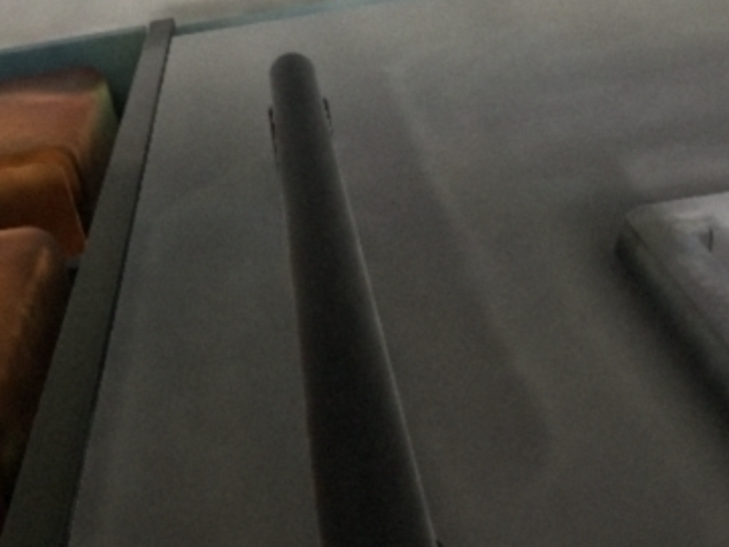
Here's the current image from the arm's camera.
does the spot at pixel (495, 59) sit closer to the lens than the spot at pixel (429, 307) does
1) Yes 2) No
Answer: 2)
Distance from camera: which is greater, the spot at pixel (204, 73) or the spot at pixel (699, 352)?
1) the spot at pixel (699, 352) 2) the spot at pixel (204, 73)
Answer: 2)
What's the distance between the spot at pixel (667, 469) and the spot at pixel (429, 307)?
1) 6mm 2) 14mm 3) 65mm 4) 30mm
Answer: 3)
